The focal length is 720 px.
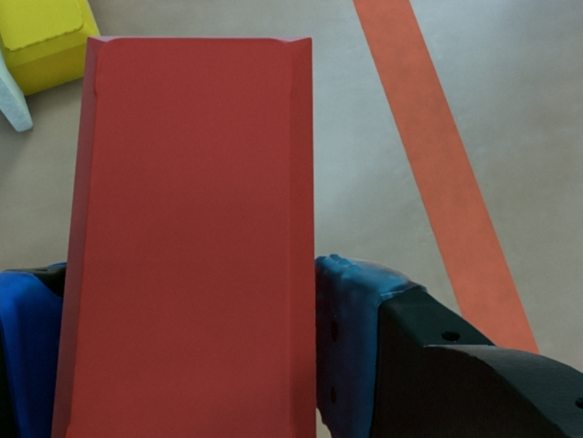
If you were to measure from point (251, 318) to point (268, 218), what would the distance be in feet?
0.04

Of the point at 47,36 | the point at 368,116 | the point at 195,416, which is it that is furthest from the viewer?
the point at 368,116

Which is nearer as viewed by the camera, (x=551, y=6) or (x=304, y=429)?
(x=304, y=429)

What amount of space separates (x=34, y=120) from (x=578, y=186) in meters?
0.19

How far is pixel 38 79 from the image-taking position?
0.24 m

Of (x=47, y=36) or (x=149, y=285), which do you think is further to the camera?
(x=47, y=36)

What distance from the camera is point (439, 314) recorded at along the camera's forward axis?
0.09 metres

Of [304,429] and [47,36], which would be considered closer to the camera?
[304,429]

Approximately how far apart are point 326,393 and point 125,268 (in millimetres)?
39

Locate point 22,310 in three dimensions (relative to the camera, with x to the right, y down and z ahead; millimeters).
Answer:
(-36, 12, 95)

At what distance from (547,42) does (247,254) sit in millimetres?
210

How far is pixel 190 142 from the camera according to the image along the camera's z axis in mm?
92

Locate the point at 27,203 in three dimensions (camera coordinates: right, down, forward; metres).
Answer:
(-0.088, -0.005, 0.238)

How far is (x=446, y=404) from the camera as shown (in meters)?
0.08

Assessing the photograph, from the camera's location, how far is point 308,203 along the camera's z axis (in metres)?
0.09

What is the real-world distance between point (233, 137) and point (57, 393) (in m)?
0.04

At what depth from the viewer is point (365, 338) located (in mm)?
96

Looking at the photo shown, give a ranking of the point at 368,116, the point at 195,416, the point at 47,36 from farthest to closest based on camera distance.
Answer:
the point at 368,116, the point at 47,36, the point at 195,416

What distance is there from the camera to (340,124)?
0.25 metres

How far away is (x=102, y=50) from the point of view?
0.10 metres

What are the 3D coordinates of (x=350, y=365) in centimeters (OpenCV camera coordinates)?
(0.8, 2.0, 10.1)

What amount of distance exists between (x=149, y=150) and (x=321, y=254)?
148 mm

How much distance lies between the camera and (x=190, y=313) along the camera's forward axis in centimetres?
8.6
